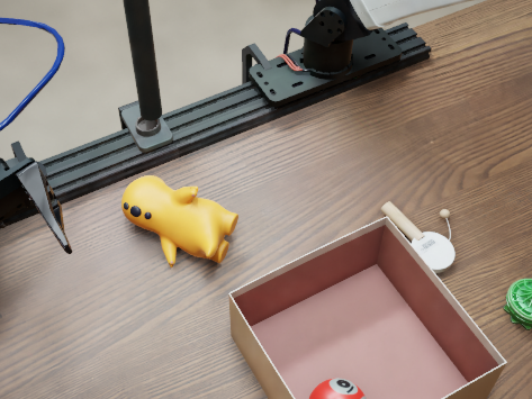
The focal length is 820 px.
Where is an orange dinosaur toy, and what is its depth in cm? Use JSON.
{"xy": [164, 212], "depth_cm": 91.1}
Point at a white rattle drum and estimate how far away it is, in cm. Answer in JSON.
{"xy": [440, 256], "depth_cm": 91.6}
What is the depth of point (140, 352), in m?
0.86
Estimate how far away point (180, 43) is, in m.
2.27
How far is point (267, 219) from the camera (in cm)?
96.5
